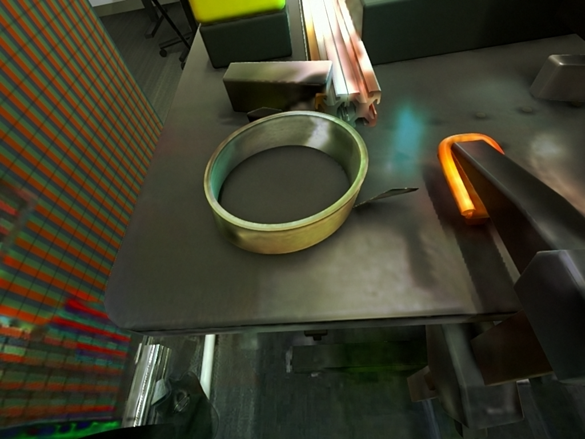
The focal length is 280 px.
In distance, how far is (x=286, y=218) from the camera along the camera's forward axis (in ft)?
0.49

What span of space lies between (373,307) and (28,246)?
0.69 m

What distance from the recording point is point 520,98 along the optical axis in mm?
174

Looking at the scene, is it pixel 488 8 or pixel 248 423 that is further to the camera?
pixel 248 423

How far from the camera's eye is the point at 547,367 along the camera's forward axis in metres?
0.09

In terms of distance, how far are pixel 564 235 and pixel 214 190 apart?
14.2 cm

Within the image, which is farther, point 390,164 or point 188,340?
point 188,340

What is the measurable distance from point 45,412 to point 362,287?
0.74m

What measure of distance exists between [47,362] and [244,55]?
68.2 cm

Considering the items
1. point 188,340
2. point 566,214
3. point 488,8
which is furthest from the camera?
point 188,340

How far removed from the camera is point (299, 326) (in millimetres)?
124

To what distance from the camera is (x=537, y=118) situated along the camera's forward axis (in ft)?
0.54

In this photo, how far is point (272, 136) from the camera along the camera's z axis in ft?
0.57

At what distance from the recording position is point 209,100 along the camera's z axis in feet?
0.74

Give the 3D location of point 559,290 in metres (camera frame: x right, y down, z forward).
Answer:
(0.070, 0.019, 0.074)

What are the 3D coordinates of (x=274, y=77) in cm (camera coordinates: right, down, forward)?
(-1.2, -9.2, 18.0)

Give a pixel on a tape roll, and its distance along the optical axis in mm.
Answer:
(292,236), 122 mm

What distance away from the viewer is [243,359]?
2.949ft
